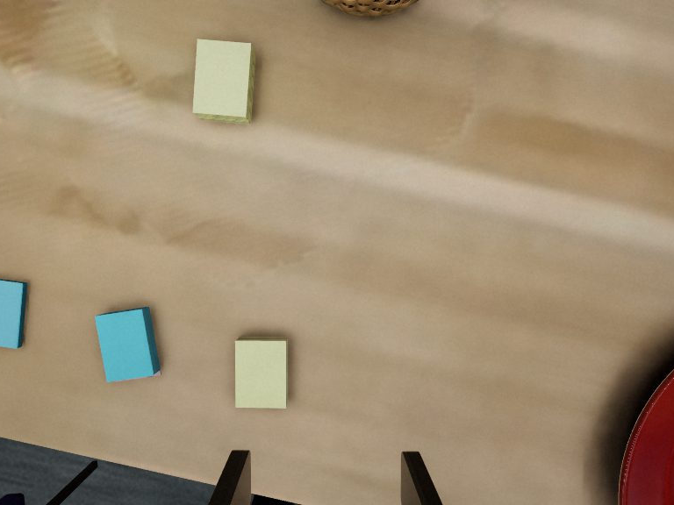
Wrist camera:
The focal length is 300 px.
The depth at the point at (267, 433) is 232 mm.
The z-distance from the camera to the point at (535, 309) is 237 mm.
The photo places the point at (423, 156) at a depth of 228 mm.
The point at (419, 460) and the point at (267, 433) are 168 mm apart.
The distance from the camera to the point at (465, 399) comes out to 237 mm.
Of the point at (419, 460) and the point at (596, 480), the one with the larger depth is the point at (596, 480).
The real-world distance between the point at (423, 156) and the point at (535, 309) is approximately 147 mm.
